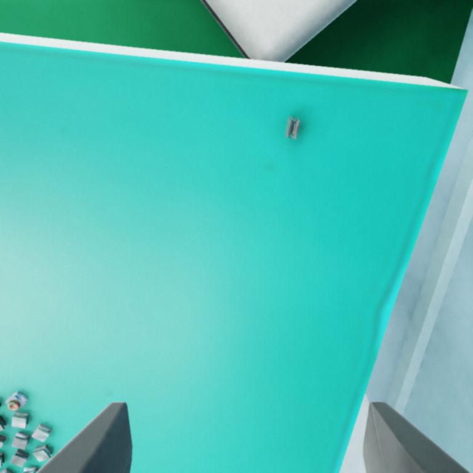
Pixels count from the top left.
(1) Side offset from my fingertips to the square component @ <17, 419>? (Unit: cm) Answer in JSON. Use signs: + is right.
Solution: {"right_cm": -9.2}
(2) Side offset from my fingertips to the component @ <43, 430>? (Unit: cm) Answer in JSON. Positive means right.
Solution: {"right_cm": -8.3}
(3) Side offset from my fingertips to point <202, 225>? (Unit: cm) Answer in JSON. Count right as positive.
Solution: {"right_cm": -1.4}
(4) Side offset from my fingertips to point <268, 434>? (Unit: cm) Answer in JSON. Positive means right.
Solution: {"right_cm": 1.1}
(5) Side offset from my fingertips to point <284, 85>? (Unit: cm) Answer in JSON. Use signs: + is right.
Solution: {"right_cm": 1.2}
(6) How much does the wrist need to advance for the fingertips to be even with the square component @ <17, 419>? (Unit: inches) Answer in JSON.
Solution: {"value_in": 2.9}
